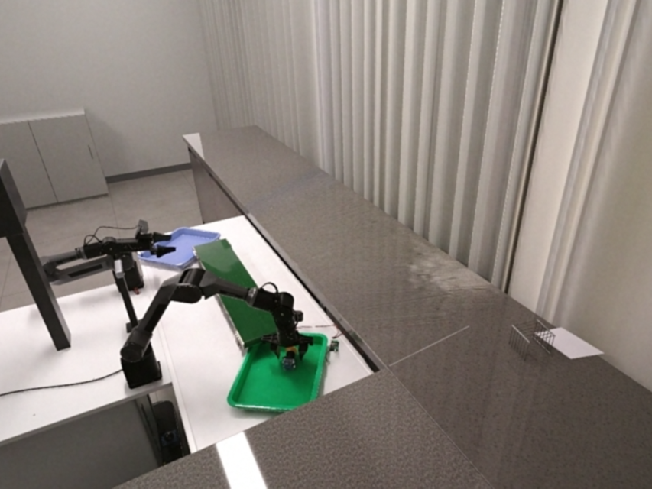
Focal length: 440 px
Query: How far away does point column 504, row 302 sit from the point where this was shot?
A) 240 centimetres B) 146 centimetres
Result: B) 146 centimetres
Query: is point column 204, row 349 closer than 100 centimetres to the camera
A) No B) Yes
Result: A) No
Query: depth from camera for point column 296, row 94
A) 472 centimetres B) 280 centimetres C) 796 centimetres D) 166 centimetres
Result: B) 280 centimetres
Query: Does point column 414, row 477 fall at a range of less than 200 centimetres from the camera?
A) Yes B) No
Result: A) Yes
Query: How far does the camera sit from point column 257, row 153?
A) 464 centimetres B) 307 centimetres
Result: B) 307 centimetres
